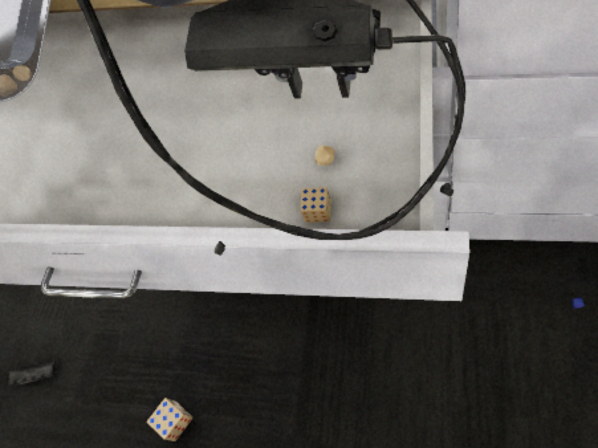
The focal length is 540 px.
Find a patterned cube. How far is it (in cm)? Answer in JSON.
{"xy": [174, 416], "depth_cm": 111.4}
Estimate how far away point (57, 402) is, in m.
1.222
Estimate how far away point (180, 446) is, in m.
1.135
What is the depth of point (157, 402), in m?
1.190
